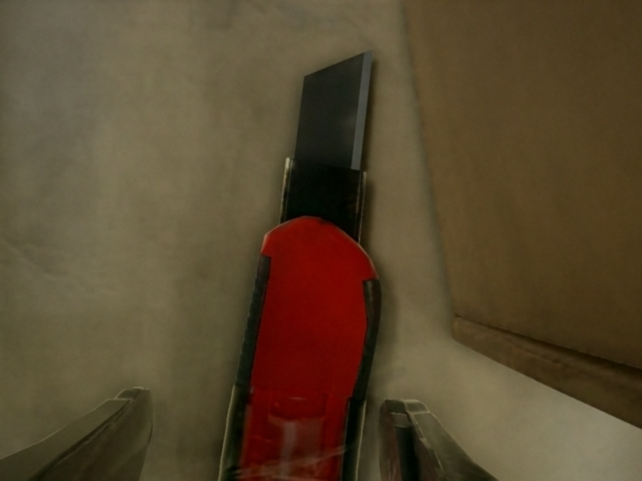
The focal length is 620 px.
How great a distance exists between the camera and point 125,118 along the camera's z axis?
16.5 centimetres

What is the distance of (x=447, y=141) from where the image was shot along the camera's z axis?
5.50 inches

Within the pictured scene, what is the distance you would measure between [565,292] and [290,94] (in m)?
0.101

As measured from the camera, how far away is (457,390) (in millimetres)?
162

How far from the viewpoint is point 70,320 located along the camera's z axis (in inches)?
6.37

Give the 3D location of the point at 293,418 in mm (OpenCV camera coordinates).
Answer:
(-6, 41, 143)

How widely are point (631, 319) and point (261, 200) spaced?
0.356 feet

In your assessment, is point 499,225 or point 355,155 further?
point 355,155

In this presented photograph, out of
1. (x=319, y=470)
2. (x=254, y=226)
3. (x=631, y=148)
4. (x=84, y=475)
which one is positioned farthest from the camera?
(x=254, y=226)

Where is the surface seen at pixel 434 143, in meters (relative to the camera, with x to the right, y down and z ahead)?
(0.028, -0.024, 0.152)

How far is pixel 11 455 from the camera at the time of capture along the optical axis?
96mm

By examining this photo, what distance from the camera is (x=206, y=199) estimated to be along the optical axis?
0.538ft

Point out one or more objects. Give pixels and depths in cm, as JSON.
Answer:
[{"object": "red box cutter knife", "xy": [334, 297], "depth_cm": 14.7}]

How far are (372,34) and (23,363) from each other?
12.7 centimetres

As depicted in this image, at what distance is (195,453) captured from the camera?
0.527 feet

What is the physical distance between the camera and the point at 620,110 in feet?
0.221

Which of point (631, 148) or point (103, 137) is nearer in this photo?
point (631, 148)

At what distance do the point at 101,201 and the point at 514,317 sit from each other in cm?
10.9
